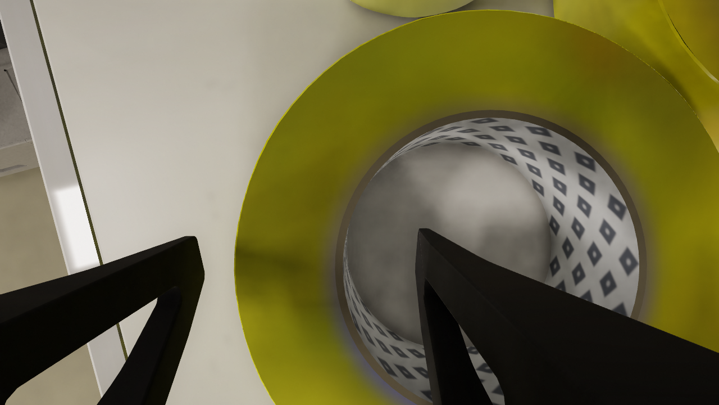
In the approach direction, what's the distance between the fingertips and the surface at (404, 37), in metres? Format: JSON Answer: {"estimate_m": 0.020}
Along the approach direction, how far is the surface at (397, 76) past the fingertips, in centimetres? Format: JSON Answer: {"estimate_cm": 1.5}
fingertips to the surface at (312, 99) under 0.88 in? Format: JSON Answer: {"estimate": false}
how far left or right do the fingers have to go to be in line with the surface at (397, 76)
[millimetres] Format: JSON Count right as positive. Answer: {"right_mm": 24}
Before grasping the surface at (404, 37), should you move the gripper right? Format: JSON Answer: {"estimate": true}
